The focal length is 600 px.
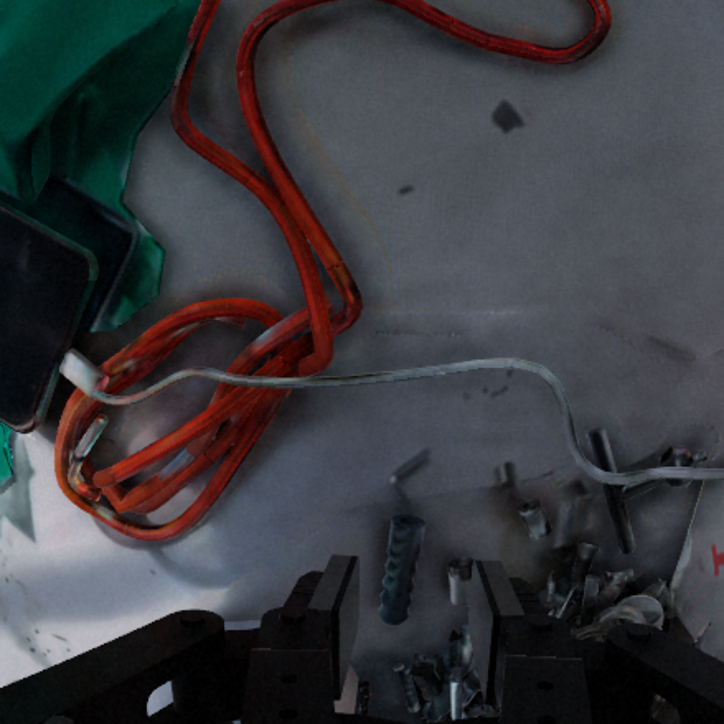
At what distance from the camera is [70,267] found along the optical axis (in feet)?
0.630

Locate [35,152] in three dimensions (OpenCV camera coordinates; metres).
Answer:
(-0.120, -0.076, 0.186)

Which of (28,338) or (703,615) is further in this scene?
(28,338)

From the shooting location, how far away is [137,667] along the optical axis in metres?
0.082

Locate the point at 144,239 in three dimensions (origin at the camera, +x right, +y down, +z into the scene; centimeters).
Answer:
(-7.9, -4.4, 20.4)

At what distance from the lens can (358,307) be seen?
199 mm

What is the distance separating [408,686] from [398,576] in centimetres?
5.6

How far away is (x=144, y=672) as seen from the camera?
82 millimetres

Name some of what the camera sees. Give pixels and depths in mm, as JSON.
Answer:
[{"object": "white charging cable", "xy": [96, 376], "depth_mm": 195}, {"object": "ribbed wall plug", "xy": [408, 528], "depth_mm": 199}, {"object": "orange coiled cable", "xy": [235, 315], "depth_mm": 200}]

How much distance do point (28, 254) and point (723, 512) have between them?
0.880ft

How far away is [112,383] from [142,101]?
0.344ft

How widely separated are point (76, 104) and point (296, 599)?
0.632 feet

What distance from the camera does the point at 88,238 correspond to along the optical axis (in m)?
0.205

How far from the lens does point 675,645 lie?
88 millimetres

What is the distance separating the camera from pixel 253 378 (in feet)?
0.568

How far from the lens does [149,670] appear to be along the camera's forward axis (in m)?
0.083

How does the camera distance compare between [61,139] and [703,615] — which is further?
[61,139]
